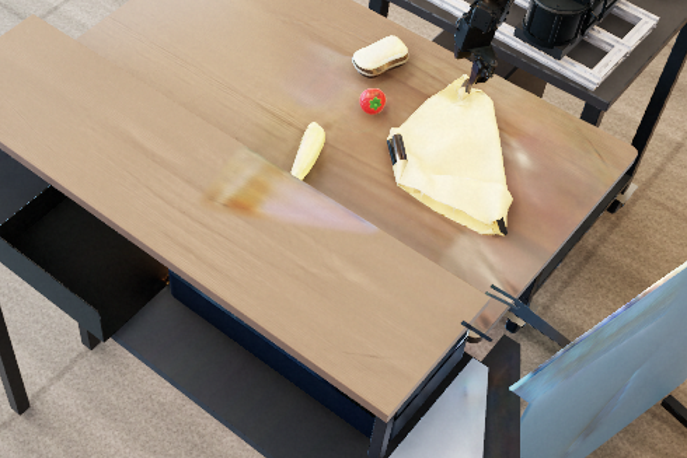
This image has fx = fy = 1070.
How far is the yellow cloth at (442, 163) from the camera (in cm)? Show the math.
Real span ≈ 16.2 cm
Endpoints: (394, 173), (501, 151)
Apparent span = sqrt((501 - 394)^2 + (173 - 151)^2) = 109 px
Depth = focal length * real span / apparent span = 1070 * 16.2 / 109 = 159.0 cm
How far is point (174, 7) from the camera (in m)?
1.770
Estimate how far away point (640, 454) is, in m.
2.062
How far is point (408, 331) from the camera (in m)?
1.253
